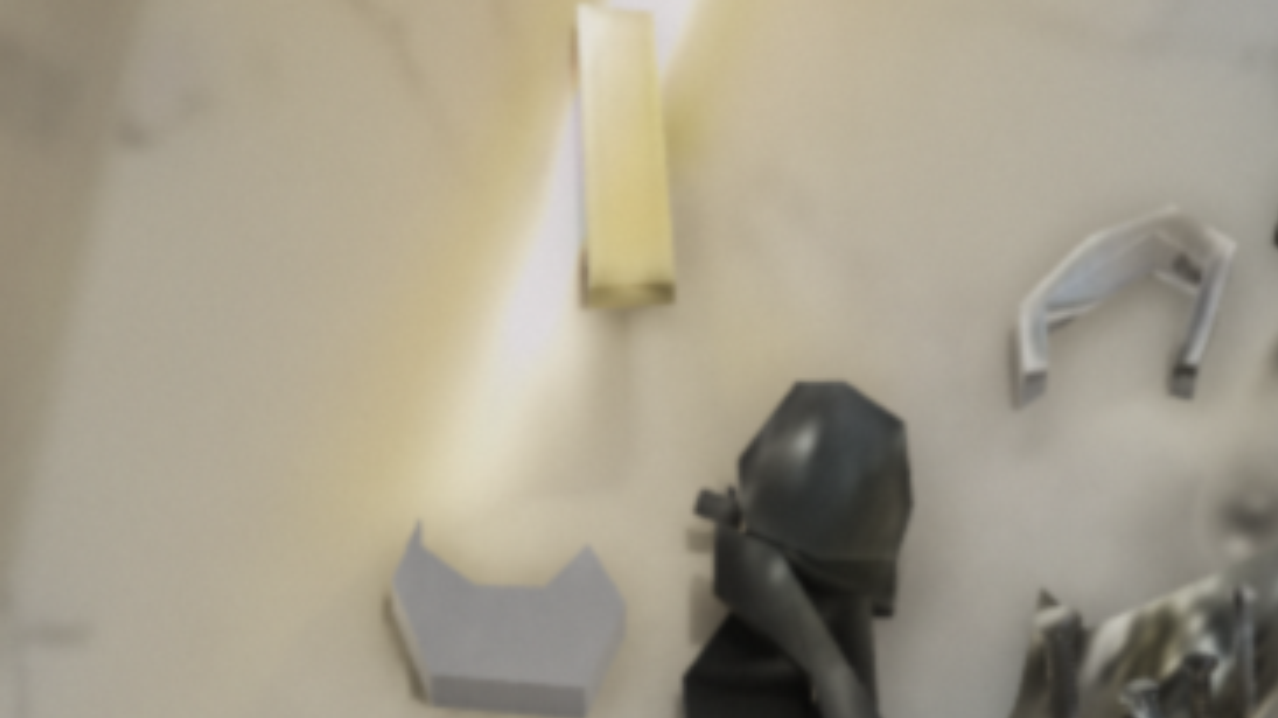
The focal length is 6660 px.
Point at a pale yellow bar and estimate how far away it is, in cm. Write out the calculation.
Position in the image: (631, 145)
Endpoints: (581, 156), (664, 152)
Apparent size = √((664 - 581)² + (156 - 152)²) = 83 px
True size ≈ 1.8 cm
Distance = focal length · true size / apparent size = 6660 · 1.8 / 83 = 144.4 cm
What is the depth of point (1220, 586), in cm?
136.9
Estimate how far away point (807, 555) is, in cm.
134.8
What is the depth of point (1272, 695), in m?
1.354
